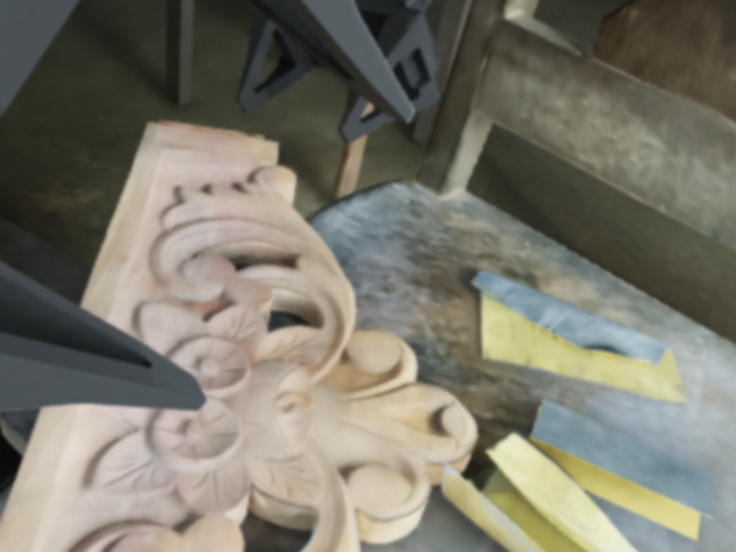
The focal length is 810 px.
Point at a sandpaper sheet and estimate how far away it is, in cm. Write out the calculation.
Location: (572, 318)
Edge pixels: (471, 282), (660, 360)
Span in the image = sqrt((660 - 471)^2 + (360 - 282)^2) = 204 px
Physical span ≈ 14.8 cm
Depth = focal length * physical span / span in the image = 810 * 14.8 / 204 = 58.8 cm
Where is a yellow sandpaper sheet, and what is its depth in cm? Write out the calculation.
Location: (605, 369)
Edge pixels: (480, 325), (683, 385)
Span in the image = sqrt((683 - 480)^2 + (385 - 325)^2) = 212 px
Physical span ≈ 14.9 cm
Depth = focal length * physical span / span in the image = 810 * 14.9 / 212 = 56.9 cm
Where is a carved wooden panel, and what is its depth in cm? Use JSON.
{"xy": [168, 498], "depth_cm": 40.9}
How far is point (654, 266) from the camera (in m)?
1.568
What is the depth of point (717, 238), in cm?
57.4
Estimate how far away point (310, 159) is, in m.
1.634
